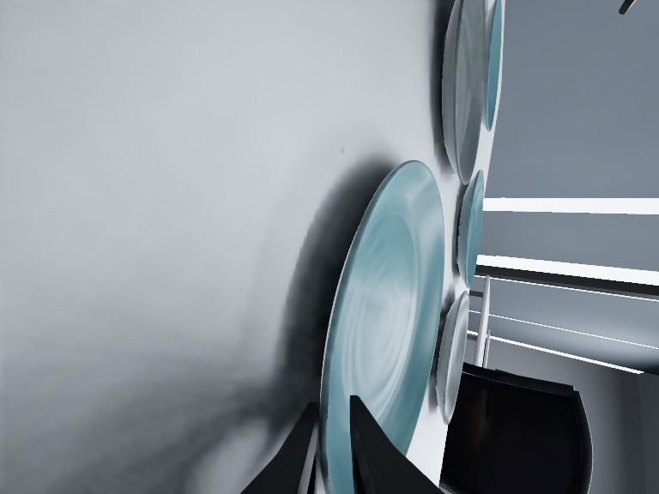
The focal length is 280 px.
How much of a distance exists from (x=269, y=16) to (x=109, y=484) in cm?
11.8

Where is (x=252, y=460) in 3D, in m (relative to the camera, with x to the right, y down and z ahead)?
(-0.025, 0.069, 0.089)

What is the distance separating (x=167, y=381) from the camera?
63mm

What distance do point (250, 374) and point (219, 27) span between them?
0.093 m

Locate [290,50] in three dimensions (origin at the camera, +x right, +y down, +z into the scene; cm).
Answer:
(-1.2, -6.1, 8.5)

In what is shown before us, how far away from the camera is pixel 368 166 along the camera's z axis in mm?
139

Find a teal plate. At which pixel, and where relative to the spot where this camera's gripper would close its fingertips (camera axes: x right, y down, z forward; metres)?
(467, 237), offset (0.177, -0.073, 0.256)

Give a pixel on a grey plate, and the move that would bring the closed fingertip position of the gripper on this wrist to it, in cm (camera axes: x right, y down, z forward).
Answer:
(453, 104), offset (9.2, -16.9, 10.8)

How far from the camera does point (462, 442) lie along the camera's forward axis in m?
0.962

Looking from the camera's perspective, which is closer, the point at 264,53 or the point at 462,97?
the point at 264,53

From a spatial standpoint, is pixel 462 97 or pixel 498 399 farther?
pixel 498 399

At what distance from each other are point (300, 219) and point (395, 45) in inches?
4.88

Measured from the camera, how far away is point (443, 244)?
8.76 inches

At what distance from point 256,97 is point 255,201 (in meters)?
0.029

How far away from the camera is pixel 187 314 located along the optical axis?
0.066 meters

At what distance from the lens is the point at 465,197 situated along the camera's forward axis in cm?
38.3

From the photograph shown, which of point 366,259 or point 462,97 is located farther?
point 462,97

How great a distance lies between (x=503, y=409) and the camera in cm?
92.8

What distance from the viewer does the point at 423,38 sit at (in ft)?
0.626
